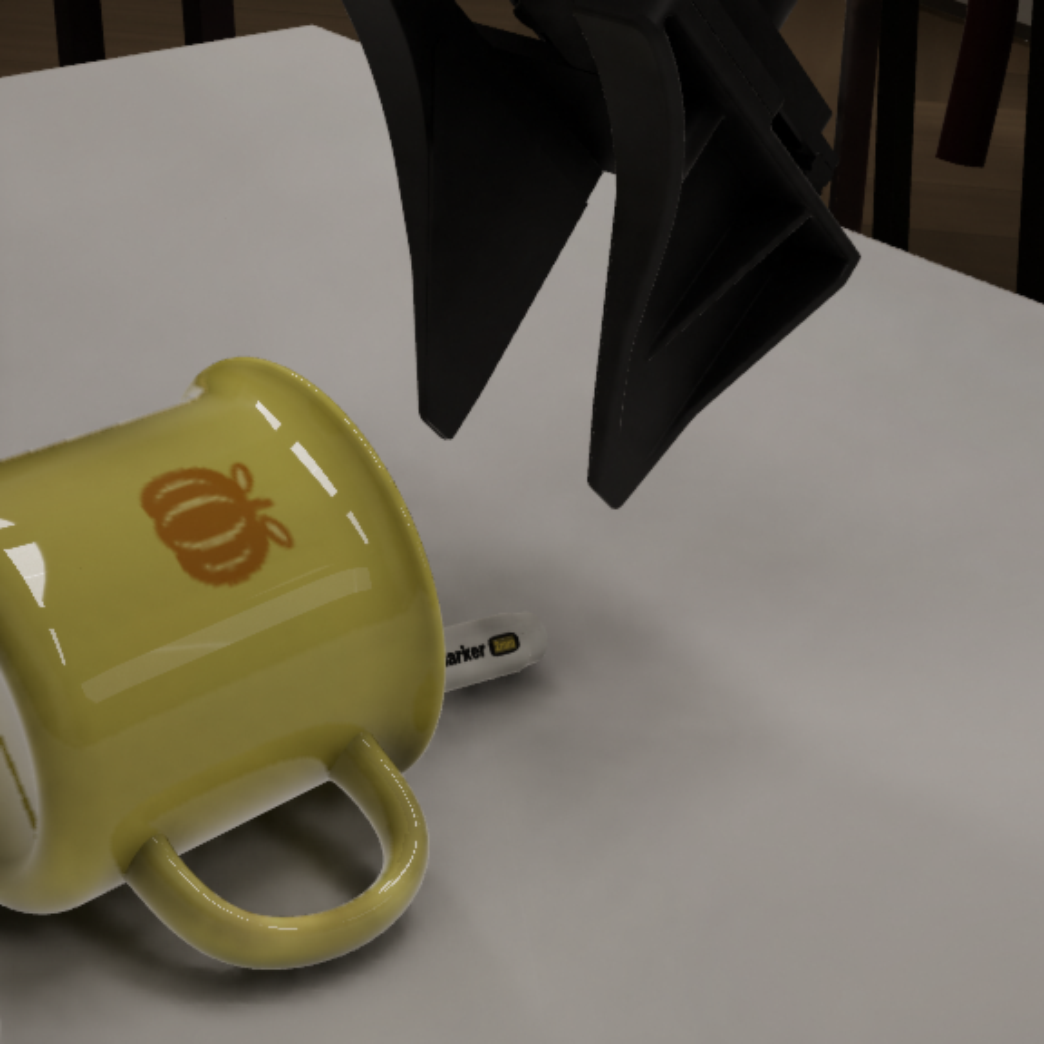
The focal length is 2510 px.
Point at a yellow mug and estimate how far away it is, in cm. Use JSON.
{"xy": [245, 606], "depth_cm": 48.2}
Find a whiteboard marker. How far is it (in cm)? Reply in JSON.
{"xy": [486, 649], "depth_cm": 58.8}
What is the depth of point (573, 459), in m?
0.72
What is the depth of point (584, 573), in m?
0.66
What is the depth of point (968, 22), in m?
1.02
